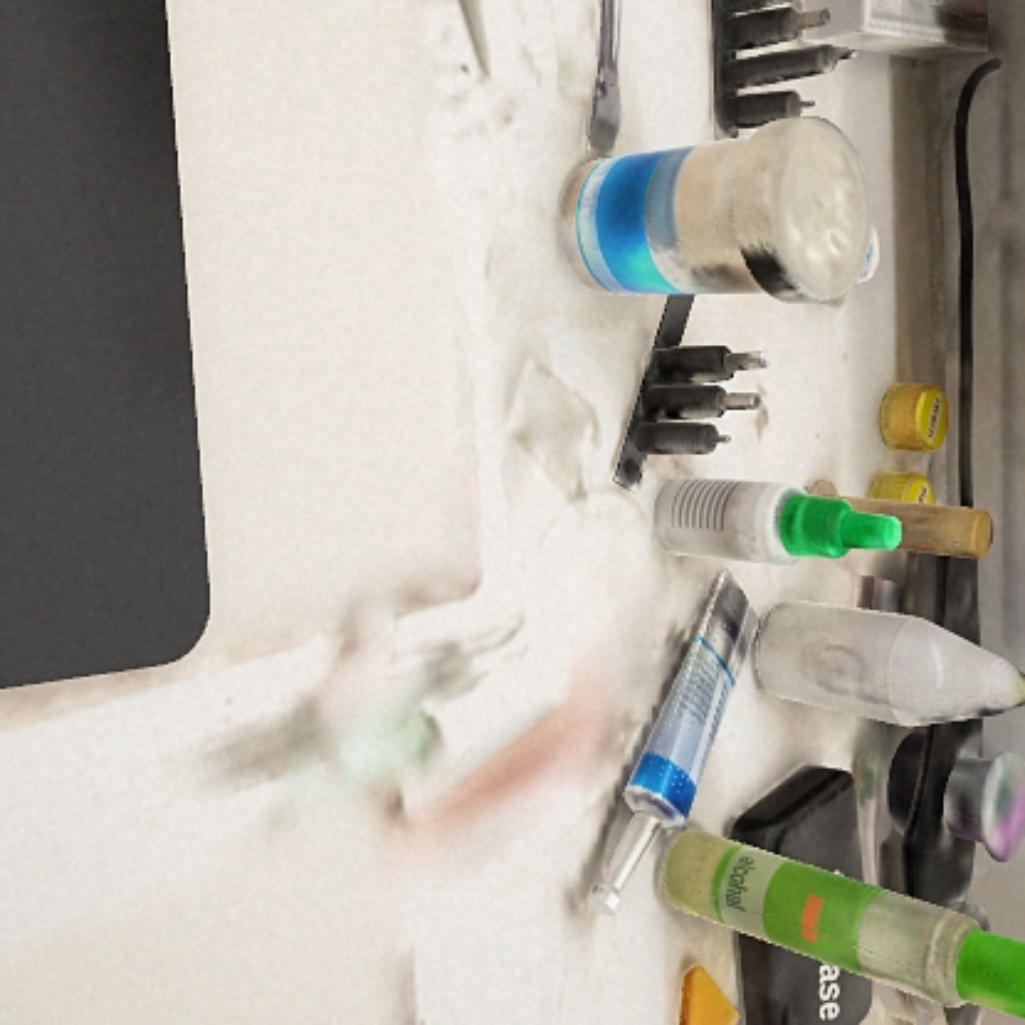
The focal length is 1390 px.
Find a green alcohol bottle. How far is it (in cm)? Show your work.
Location: (920, 939)
Endpoints: (664, 863), (958, 961)
Size in pixels = sqrt((958 - 664)^2 + (961 - 863)^2) = 310 px
True size: about 10.2 cm
Distance = focal length * true size / size in pixels = 1390 * 10.2 / 310 = 45.7 cm
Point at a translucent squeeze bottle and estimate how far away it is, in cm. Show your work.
Location: (949, 668)
Endpoints: (924, 726), (943, 630)
Size in pixels = sqrt((943 - 924)^2 + (726 - 630)^2) = 98 px
True size: about 3.4 cm
Distance = focal length * true size / size in pixels = 1390 * 3.4 / 98 = 48.2 cm
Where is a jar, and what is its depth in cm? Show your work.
Location: (633, 235)
Endpoints: (652, 151), (665, 293)
Size in pixels = sqrt((665 - 652)^2 + (293 - 151)^2) = 143 px
True size: about 4.3 cm
Distance = focal length * true size / size in pixels = 1390 * 4.3 / 143 = 41.8 cm
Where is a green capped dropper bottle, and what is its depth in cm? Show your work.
Location: (757, 512)
Endpoints: (723, 560), (732, 479)
Size in pixels = sqrt((732 - 723)^2 + (560 - 479)^2) = 81 px
True size: about 2.7 cm
Distance = focal length * true size / size in pixels = 1390 * 2.7 / 81 = 46.3 cm
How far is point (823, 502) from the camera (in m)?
0.44
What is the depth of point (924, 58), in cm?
58.0
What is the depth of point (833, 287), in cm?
39.9
